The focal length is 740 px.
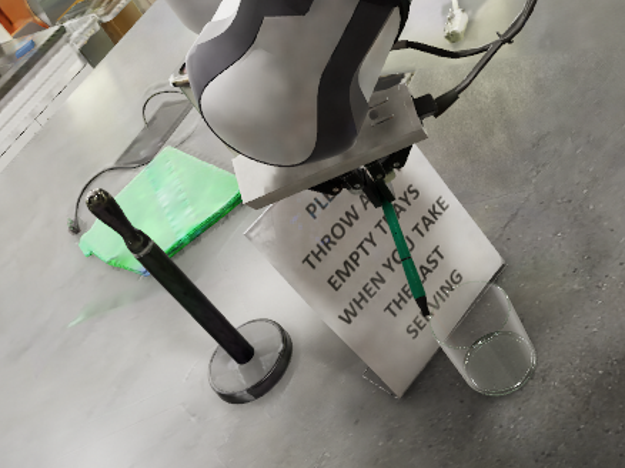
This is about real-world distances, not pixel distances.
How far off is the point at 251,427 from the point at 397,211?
31.9 centimetres

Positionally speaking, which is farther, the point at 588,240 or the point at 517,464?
the point at 588,240

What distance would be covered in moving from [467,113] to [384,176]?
49.8cm

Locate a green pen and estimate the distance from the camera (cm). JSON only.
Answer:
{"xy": [398, 241], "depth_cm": 67.4}

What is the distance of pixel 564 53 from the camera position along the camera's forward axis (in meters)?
1.078

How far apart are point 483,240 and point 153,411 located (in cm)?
49.3

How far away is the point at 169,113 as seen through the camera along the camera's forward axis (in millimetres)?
1654

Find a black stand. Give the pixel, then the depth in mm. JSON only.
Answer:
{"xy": [256, 360], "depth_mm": 934}

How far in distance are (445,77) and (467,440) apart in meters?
0.643

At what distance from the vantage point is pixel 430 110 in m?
0.478

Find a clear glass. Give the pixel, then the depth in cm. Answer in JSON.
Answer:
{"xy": [505, 346], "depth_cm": 70.6}

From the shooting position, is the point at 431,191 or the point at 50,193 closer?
the point at 431,191

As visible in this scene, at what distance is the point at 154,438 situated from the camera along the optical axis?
3.146ft

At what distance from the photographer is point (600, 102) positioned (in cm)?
97.1

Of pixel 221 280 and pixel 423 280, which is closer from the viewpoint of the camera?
pixel 423 280

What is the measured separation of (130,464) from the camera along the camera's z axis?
0.949 metres

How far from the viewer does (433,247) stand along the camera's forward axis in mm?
811

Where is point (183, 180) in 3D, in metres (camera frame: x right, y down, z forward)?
(-0.241, -0.100, 1.365)

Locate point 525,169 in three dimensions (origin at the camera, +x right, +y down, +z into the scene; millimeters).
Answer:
(273, -83, 955)

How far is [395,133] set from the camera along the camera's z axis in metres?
0.480
